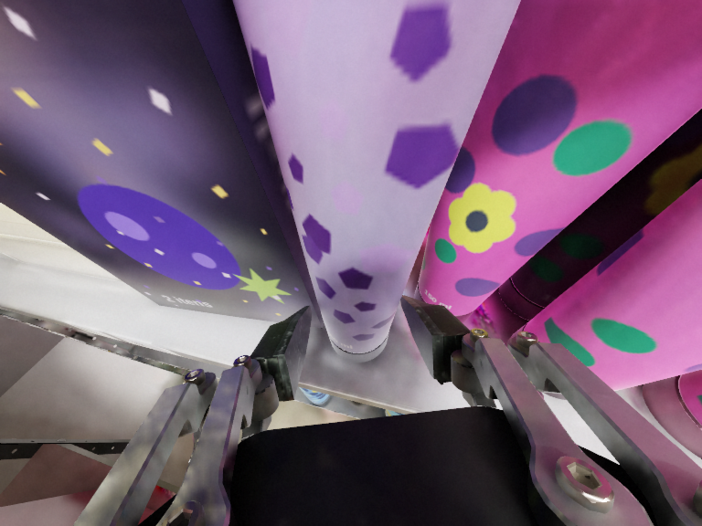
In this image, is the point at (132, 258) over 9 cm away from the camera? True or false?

True

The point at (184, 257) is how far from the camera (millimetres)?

About 134 mm

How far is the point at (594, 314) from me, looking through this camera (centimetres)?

About 9.6 cm

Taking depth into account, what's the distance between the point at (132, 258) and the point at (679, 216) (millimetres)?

About 261 mm

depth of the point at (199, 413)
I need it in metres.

About 0.059 m

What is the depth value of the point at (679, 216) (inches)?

About 2.6 in

